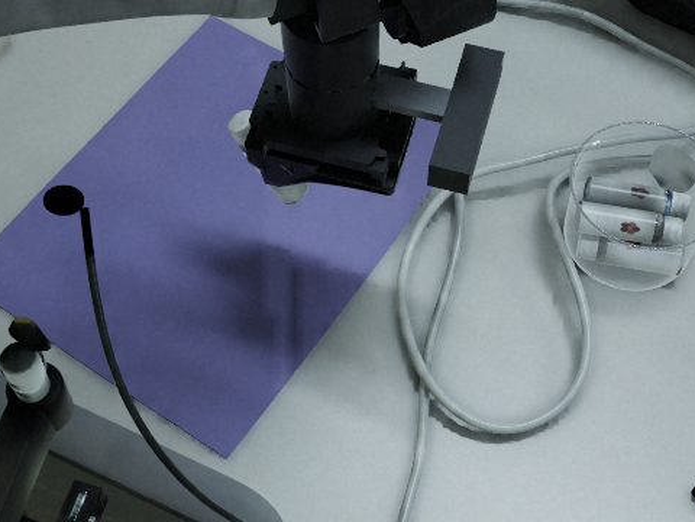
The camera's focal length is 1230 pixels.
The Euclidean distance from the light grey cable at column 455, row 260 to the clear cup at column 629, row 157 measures 6.3 inches.
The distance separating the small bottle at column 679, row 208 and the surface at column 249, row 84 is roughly 14.4 inches.
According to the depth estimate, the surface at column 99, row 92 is 40.6 inches from the camera.
